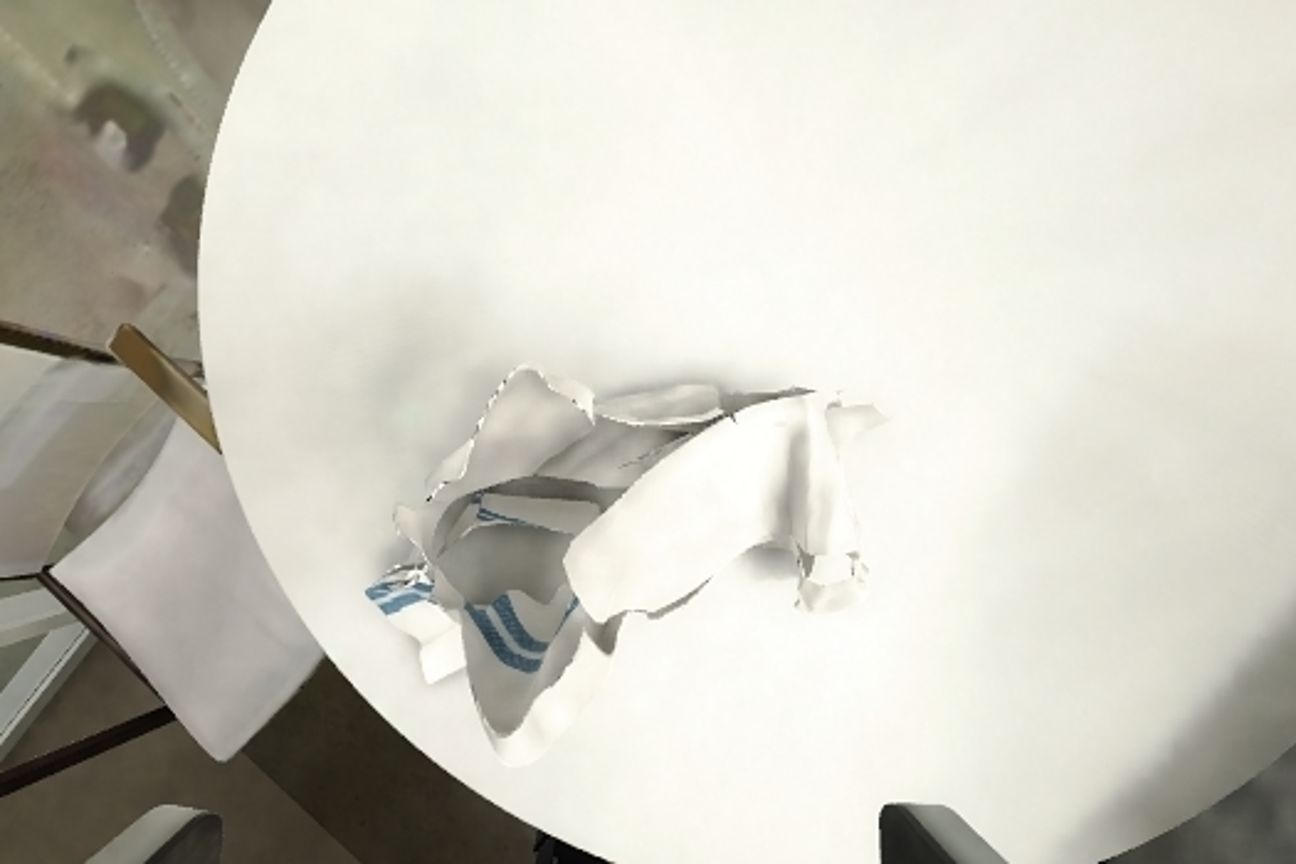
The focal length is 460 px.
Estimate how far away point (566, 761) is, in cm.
31.3
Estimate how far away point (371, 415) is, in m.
0.336
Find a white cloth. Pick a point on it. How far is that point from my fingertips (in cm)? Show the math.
Where the fingertips would meet: pixel (558, 797), depth: about 6.7 cm
White cloth: pixel (773, 480), depth: about 24.1 cm
Ahead = object depth - fingertip depth = 24.1 - 6.7 = 17.4 cm
Right of the fingertips: about 10.3 cm
Down from the fingertips: about -2.2 cm
Total distance = sqrt(ahead^2 + right^2 + down^2) = sqrt(17.4^2 + 10.3^2 + (-2.2)^2) = 20.3 cm
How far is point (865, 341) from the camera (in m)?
0.319
